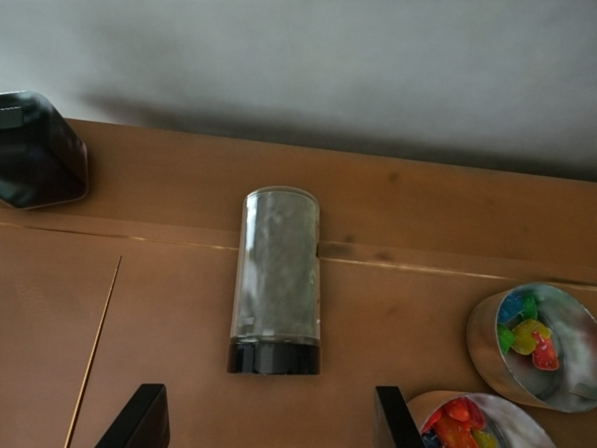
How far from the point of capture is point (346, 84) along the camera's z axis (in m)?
0.226

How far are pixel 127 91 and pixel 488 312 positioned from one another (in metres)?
0.281

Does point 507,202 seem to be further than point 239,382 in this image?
Yes

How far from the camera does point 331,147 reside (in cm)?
29.0

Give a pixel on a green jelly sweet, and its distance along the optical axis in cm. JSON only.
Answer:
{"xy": [529, 305], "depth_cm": 18.7}

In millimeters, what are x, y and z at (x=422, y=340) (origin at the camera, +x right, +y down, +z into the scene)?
(71, 67, 188)

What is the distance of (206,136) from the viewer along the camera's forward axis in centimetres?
22.8

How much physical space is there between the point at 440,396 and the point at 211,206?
0.162 meters

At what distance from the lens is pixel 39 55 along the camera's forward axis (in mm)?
219

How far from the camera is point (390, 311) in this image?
0.634 feet

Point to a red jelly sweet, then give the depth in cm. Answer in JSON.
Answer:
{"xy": [544, 357], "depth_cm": 17.9}

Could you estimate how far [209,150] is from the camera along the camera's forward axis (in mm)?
224

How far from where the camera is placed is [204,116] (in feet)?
0.867

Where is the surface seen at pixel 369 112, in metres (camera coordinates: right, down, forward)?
(0.054, -0.085, 0.249)

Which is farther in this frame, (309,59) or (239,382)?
(309,59)

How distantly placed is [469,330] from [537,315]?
50 millimetres

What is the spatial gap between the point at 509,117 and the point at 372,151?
104mm

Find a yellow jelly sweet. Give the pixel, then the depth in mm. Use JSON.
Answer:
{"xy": [521, 344], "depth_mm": 182}

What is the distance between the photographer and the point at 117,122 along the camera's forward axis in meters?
0.276

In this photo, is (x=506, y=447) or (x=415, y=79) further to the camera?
(x=415, y=79)
